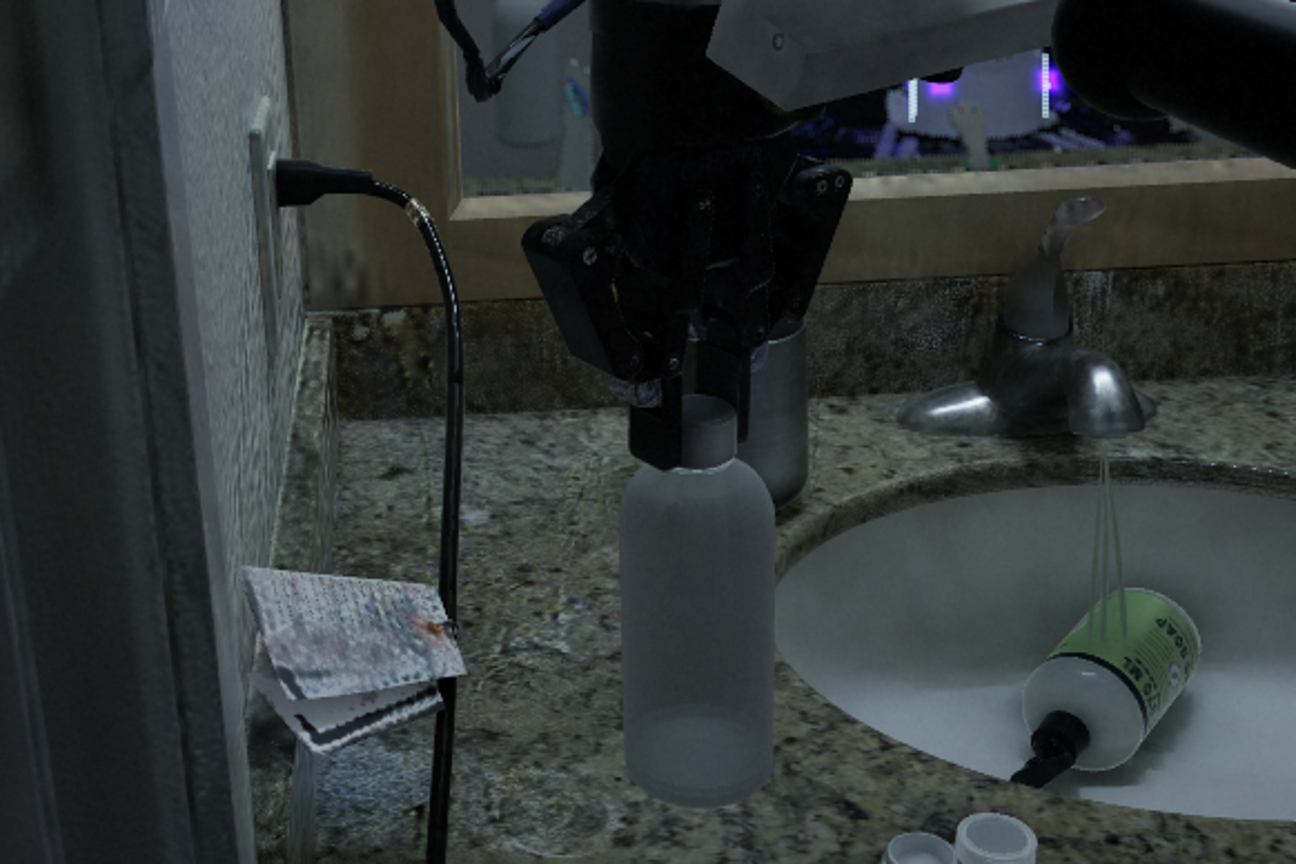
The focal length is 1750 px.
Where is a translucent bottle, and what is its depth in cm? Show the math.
Position in the image: (722, 557)
Edges: (621, 633), (774, 633)
Size in the image = 774 - 621 = 153 px
Actual size: about 5.7 cm
Distance from the camera = focal length * actual size / size in the image = 1750 * 5.7 / 153 = 65.2 cm
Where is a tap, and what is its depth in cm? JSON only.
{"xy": [1056, 368], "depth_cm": 101.3}
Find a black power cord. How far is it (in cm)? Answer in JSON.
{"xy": [299, 172], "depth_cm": 86.0}
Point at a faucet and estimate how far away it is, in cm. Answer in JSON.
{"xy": [1027, 290], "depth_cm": 107.1}
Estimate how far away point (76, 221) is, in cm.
48.0
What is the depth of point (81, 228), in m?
0.481
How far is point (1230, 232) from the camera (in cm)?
112.1
